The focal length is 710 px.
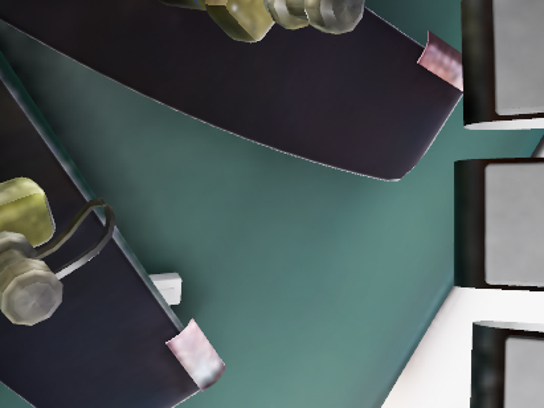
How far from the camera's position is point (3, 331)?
0.774 feet

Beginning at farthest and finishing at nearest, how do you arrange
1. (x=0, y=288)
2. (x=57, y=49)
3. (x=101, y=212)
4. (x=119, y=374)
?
(x=119, y=374)
(x=101, y=212)
(x=57, y=49)
(x=0, y=288)

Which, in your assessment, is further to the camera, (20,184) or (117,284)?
(117,284)

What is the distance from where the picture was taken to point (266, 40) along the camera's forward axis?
0.231 m

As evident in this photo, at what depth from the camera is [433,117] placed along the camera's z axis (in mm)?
286

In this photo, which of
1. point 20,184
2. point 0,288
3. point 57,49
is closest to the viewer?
point 0,288

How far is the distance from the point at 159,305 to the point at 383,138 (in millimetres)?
107

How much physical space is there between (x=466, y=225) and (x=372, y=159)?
0.128 metres

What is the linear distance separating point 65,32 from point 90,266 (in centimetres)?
7.8

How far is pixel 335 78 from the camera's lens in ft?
0.832

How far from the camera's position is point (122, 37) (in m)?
0.206

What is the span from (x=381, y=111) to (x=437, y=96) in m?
0.027

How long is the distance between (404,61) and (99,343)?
0.151m

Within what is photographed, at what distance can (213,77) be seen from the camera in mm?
229

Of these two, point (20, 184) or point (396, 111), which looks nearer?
point (20, 184)

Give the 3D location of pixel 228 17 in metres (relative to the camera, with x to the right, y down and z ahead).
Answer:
(-0.010, -0.043, 0.162)

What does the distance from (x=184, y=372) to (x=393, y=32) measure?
0.150 metres

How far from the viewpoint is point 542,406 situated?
141 mm

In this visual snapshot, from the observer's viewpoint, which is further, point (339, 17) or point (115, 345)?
point (115, 345)

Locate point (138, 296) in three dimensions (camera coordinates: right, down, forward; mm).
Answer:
(-46, 32, 249)

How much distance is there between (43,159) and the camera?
20.8cm

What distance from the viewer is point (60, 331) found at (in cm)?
24.5

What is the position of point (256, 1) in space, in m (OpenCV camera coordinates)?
(-0.004, -0.046, 0.162)
